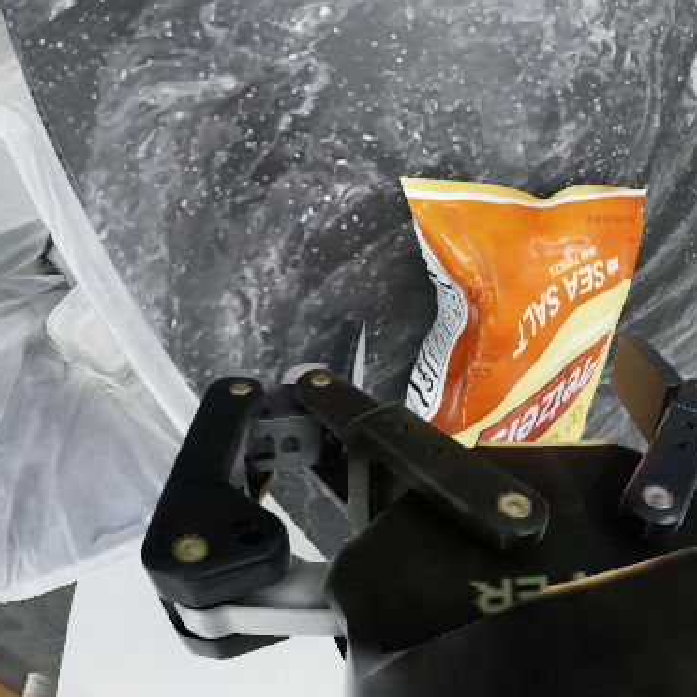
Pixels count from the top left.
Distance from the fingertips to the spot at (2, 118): 319 millimeters.
